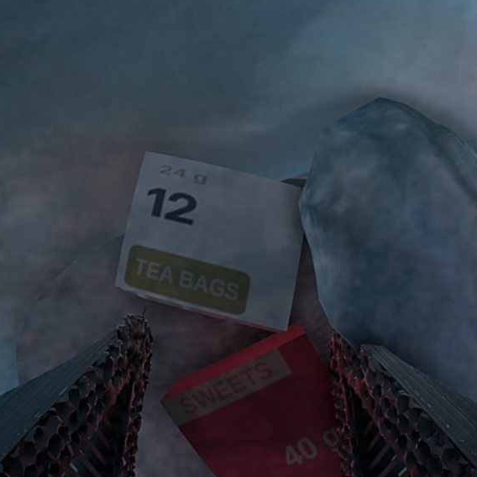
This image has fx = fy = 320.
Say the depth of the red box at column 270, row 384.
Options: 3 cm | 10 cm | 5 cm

10 cm

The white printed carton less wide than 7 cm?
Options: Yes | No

Yes

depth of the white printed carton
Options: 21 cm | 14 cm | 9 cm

9 cm

